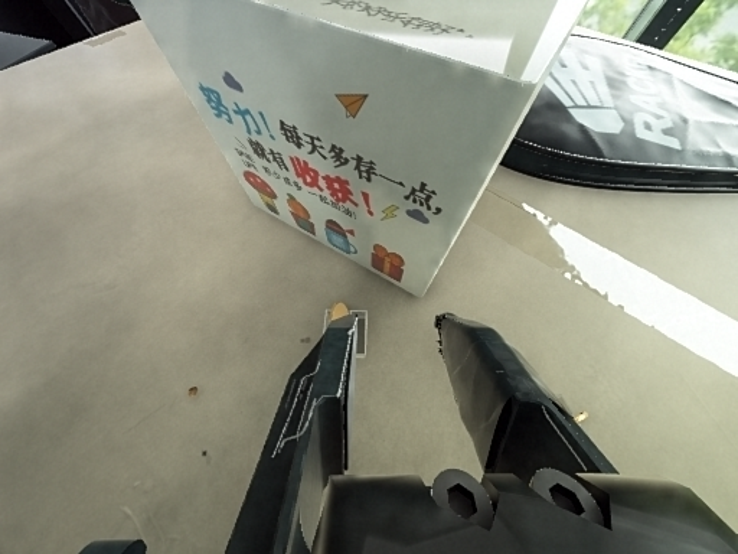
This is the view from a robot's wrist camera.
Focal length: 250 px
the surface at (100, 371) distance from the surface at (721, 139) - 52.7 cm
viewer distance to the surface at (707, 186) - 22.7 cm
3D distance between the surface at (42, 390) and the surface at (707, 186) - 54.9 cm
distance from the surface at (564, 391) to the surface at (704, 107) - 31.4 cm
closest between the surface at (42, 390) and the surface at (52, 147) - the surface at (42, 390)
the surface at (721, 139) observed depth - 21.9 cm
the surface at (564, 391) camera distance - 15.9 cm
